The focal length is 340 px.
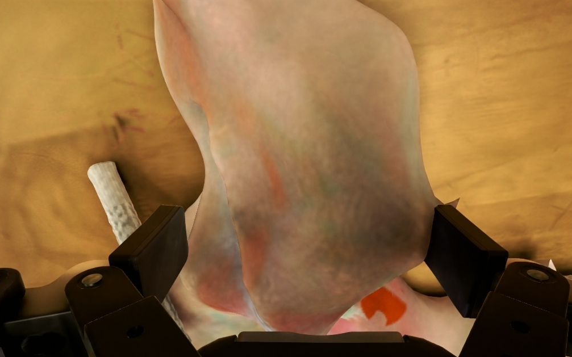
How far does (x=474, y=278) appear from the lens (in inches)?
3.49

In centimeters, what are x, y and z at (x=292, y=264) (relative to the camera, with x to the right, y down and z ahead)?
(0.2, 2.9, 11.6)

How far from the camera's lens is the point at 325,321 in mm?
130

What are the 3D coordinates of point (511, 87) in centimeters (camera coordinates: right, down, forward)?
(10.7, -4.3, 16.2)

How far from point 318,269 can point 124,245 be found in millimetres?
59

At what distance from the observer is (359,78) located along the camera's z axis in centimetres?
10.9

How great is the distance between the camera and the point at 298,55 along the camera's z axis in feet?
0.350

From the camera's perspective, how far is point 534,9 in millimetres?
151

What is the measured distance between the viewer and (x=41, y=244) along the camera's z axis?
0.198 metres

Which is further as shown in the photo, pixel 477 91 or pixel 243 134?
pixel 477 91

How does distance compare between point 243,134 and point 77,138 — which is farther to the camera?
point 77,138

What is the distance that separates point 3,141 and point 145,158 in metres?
0.074

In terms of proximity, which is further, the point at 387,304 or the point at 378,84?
the point at 387,304

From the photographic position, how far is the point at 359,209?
10.1 centimetres

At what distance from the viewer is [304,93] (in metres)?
0.098

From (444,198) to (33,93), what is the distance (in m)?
0.216

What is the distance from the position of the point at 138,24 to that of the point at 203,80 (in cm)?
6.2
